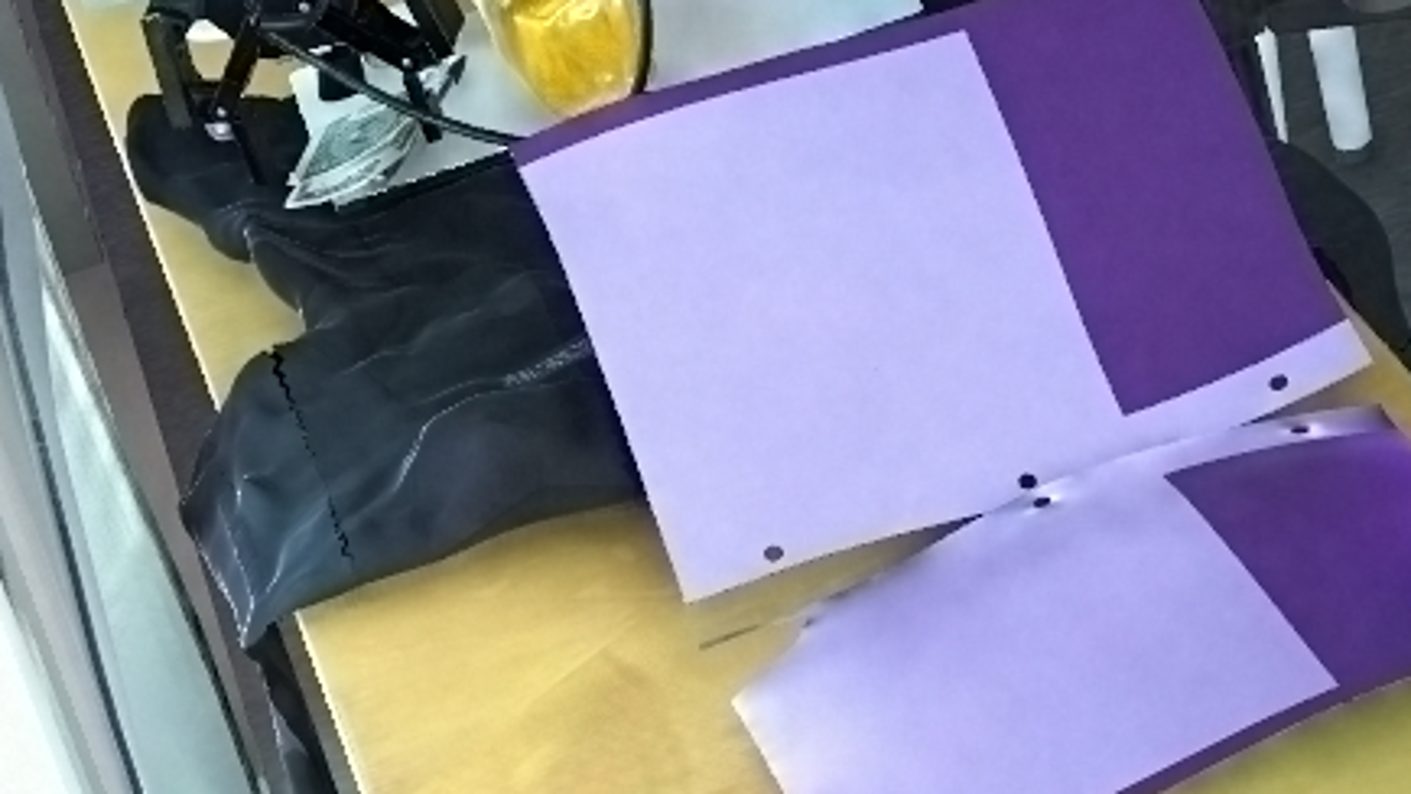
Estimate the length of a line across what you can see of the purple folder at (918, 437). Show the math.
Physical size ≈ 28.7 cm
Opposite edges: (665, 543), (1319, 271)
Size in the image = √((1319 - 665)² + (543 - 271)²) = 708 px
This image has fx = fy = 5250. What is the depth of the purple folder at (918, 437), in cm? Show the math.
Distance = focal length · physical size / size in the image = 5250 · 28.7 / 708 = 212.8 cm
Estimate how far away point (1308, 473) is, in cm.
202.4
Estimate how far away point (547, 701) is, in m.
2.080
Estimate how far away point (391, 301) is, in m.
2.384
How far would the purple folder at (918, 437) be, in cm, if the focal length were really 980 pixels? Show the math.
Distance = focal length · physical size / size in the image = 980 · 28.7 / 708 = 39.7 cm
